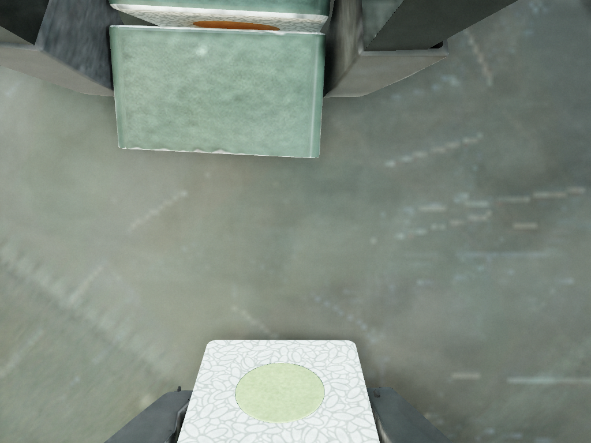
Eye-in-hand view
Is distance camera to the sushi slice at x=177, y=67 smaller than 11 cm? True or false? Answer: true
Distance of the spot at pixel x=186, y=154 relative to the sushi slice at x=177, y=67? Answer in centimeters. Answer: approx. 4.4 cm
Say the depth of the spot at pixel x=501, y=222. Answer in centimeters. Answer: approx. 12.3 cm
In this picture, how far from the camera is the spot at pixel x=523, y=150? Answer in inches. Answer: approx. 4.6 in
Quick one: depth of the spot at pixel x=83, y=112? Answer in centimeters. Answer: approx. 11.5 cm
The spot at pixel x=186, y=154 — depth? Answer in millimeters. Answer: approx. 118 mm
